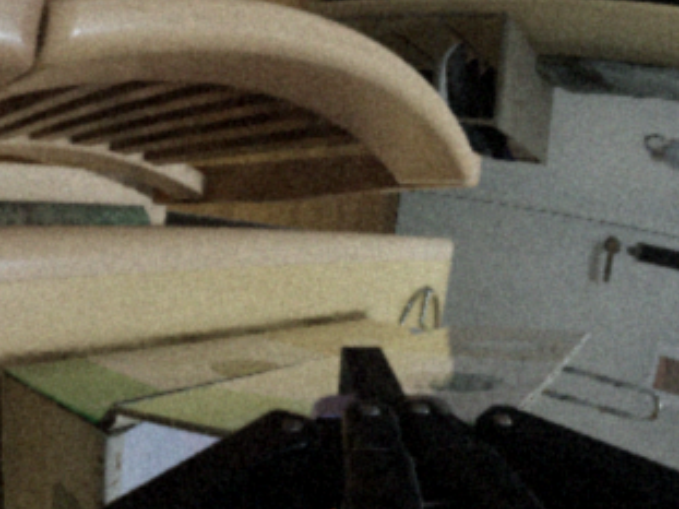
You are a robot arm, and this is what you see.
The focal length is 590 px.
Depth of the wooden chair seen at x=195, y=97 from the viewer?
35.6 cm
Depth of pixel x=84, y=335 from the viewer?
29.6 cm
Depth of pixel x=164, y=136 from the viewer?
49.2 cm
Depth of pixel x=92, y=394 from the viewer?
23.9 cm
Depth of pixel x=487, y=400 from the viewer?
22.1 cm
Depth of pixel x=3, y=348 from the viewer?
25.2 cm
